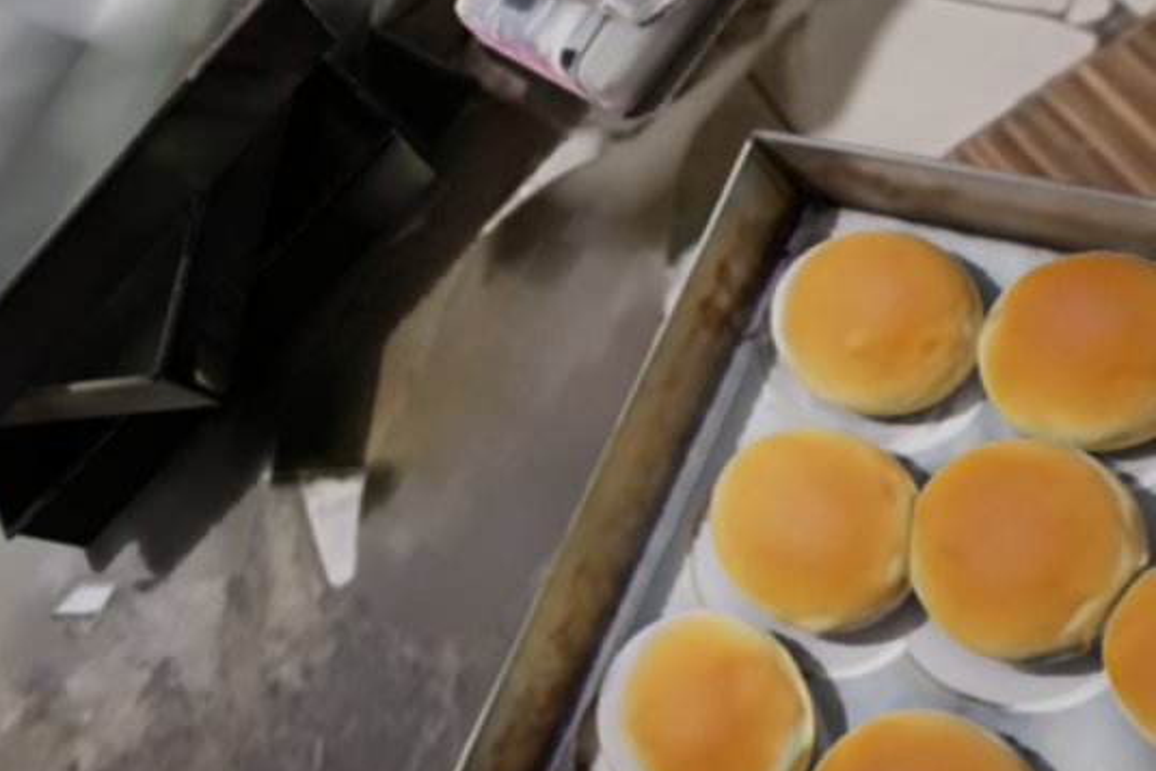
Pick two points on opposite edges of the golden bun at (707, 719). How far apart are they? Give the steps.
True size ≈ 10.7 cm
Opposite edges: (596, 719), (812, 719)
Size in pixels = 812 − 596 = 216 px
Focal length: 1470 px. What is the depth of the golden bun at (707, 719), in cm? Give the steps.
Depth = focal length × true size / size in pixels = 1470 × 10.7 / 216 = 72.8 cm
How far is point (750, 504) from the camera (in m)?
0.752
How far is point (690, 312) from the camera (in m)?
0.803
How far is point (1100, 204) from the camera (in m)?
0.690
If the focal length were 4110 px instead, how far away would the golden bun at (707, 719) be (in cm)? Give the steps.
Depth = focal length × true size / size in pixels = 4110 × 10.7 / 216 = 203.6 cm
